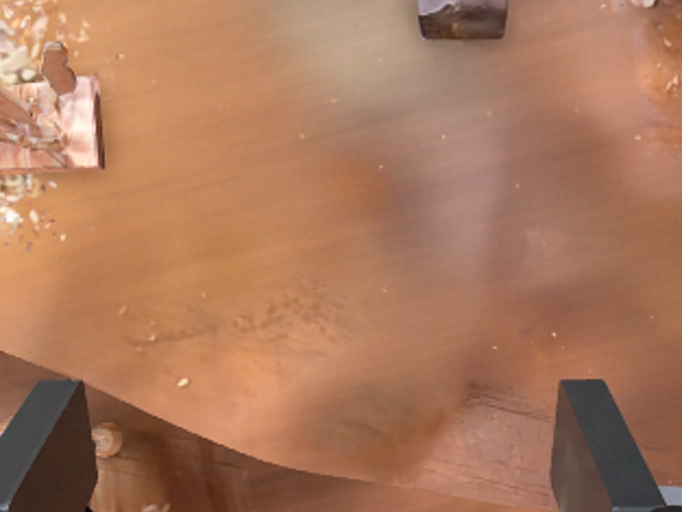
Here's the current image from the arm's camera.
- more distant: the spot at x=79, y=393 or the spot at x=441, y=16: The spot at x=441, y=16.
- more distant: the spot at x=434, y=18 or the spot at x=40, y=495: The spot at x=434, y=18.
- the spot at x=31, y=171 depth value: 56.1 centimeters.
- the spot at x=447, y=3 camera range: 53.8 centimeters.
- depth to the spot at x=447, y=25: 55.4 centimeters.
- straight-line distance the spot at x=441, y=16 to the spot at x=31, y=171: 27.3 centimeters.
